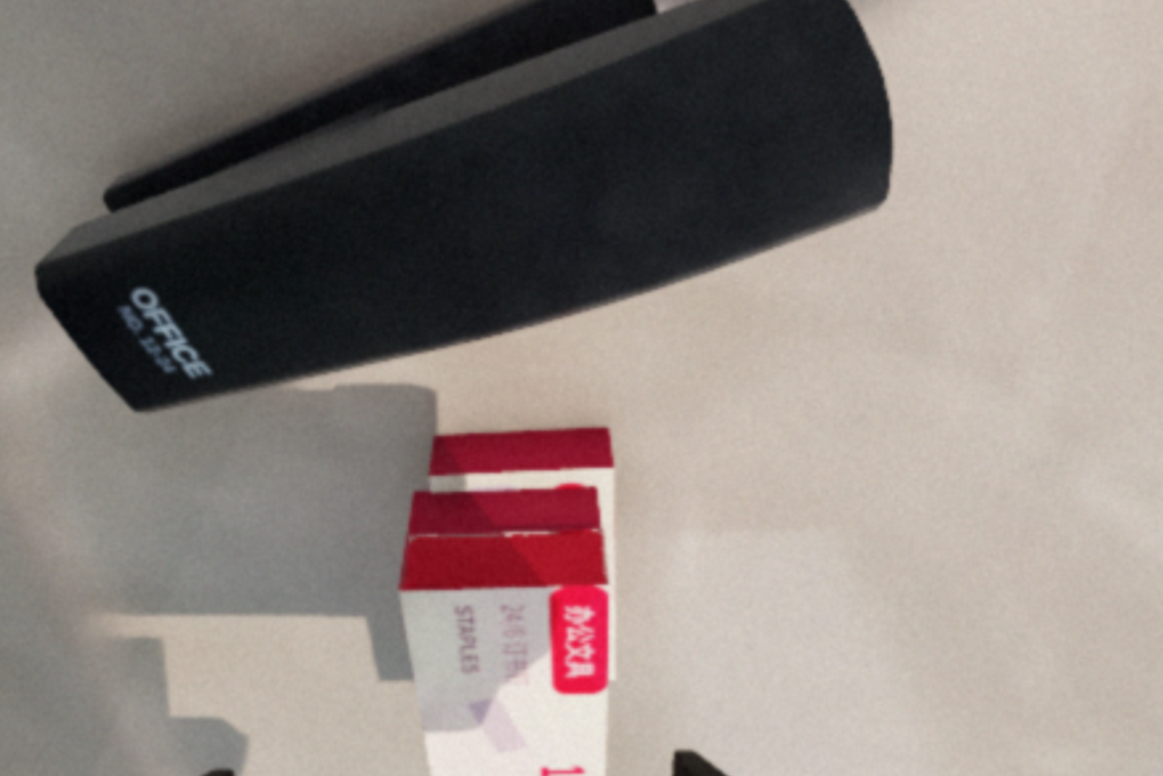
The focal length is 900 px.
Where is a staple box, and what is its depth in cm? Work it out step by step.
Position in the image: (535, 655)
Edges: (412, 668), (607, 663)
Size in the image = √((607 - 412)² + (668 - 663)²) = 195 px
Physical size ≈ 3.8 cm
Distance = focal length × physical size / size in the image = 900 × 3.8 / 195 = 17.5 cm
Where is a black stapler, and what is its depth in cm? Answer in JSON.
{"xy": [542, 179], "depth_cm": 10.5}
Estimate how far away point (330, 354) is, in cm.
12.9
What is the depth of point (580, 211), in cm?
10.7
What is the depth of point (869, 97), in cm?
9.9
